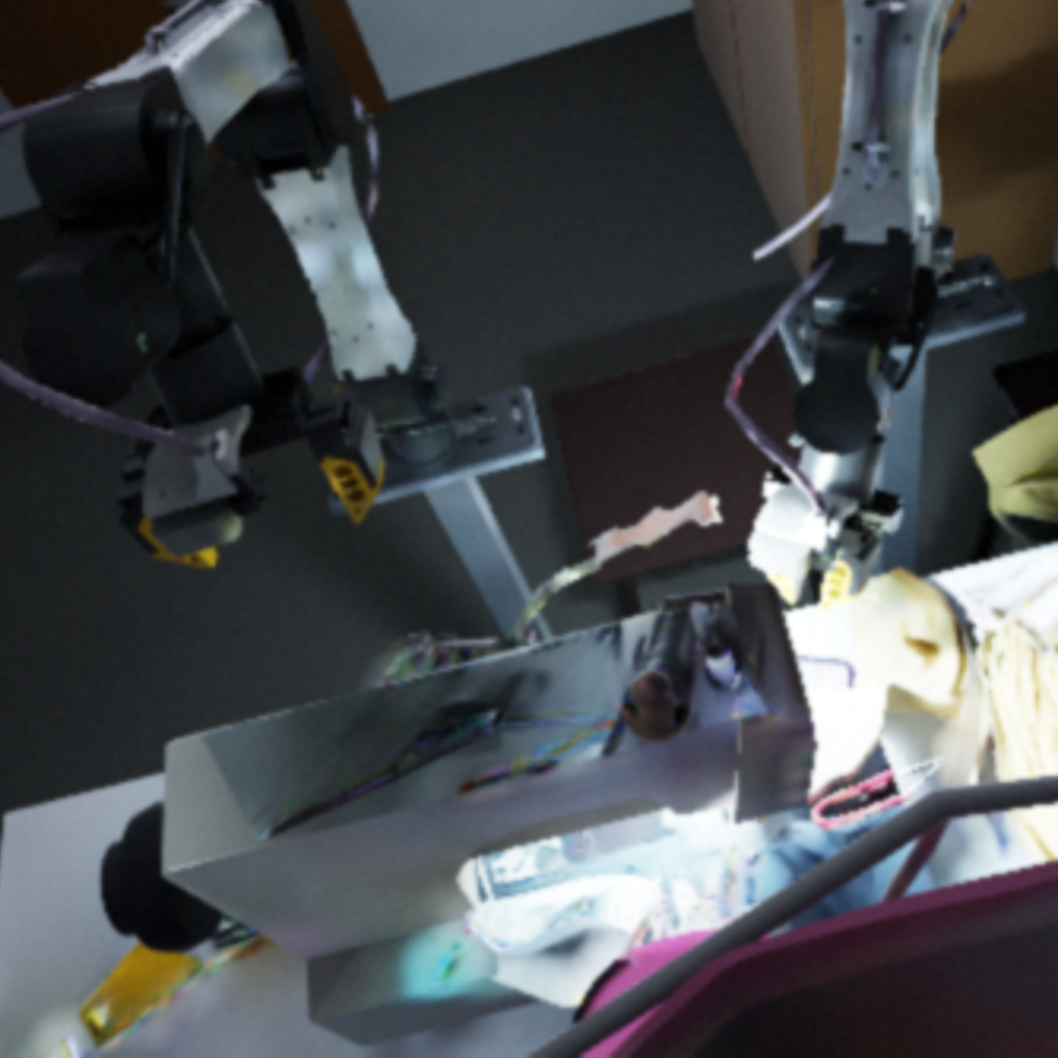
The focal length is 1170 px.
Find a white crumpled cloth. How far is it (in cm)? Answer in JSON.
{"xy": [514, 929], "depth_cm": 79.8}
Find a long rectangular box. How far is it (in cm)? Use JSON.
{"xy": [460, 745], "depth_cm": 68.1}
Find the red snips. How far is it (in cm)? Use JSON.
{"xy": [869, 787], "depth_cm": 82.6}
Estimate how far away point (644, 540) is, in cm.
78.7
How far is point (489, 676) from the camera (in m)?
0.703
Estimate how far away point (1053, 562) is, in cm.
94.0
